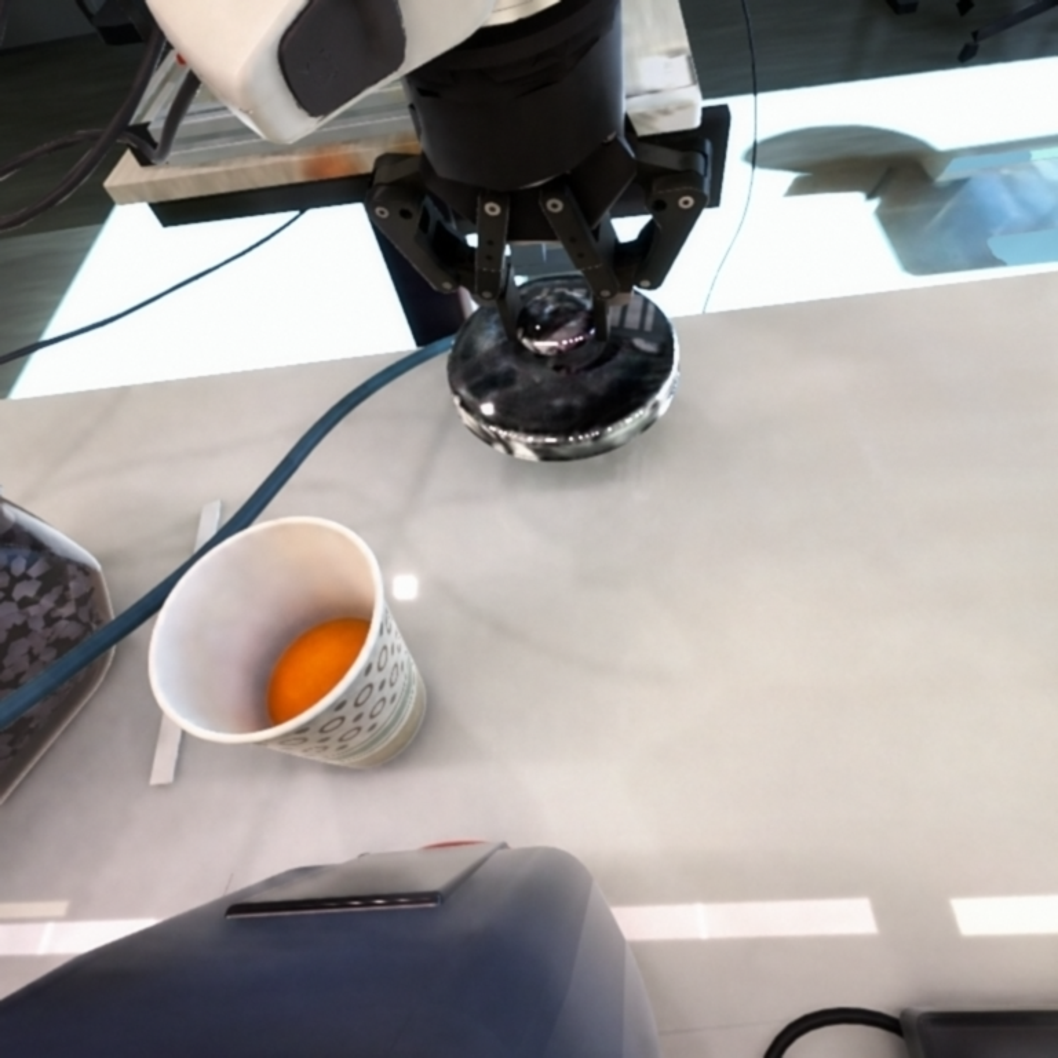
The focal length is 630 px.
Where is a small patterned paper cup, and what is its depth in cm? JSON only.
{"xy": [270, 569], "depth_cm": 27.1}
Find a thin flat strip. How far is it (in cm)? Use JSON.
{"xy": [159, 772], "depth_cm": 32.0}
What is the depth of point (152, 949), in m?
0.110
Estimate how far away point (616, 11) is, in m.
0.186
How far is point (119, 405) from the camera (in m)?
0.478
